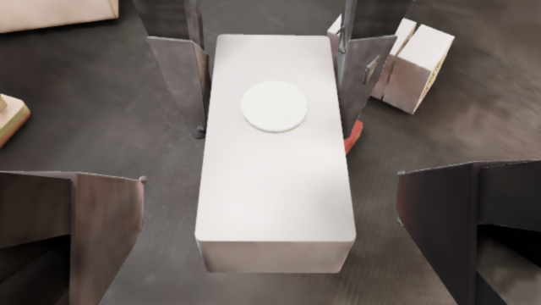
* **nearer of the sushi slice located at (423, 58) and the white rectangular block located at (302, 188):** the white rectangular block
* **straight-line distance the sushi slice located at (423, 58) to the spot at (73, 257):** 21.1 cm
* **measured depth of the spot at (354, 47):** 10.7 cm
